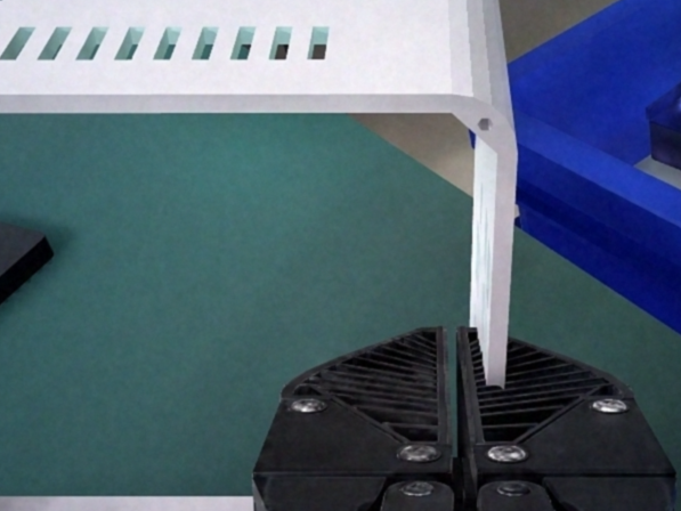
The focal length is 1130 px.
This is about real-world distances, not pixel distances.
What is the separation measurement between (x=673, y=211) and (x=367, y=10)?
40.1 centimetres

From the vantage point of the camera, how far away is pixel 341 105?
0.458 feet

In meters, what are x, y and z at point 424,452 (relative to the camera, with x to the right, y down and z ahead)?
(0.010, 0.024, 0.138)

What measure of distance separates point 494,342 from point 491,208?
2.0 centimetres

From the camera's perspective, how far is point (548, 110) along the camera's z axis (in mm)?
677

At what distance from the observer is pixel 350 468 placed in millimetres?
135

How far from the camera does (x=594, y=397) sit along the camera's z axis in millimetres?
159

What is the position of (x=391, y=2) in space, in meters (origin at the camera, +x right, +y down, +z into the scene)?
(0.007, -0.036, 0.160)

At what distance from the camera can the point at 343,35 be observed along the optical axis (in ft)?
0.498

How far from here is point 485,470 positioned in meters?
0.133

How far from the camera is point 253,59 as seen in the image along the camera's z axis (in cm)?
14.7

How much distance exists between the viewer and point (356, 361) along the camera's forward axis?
0.182 m

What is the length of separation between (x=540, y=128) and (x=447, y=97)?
0.482m

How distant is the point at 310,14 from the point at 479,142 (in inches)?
1.73

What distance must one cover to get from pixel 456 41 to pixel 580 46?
54.4 centimetres

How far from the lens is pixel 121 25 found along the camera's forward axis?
157 millimetres

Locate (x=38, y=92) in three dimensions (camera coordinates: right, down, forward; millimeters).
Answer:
(-37, -20, 142)
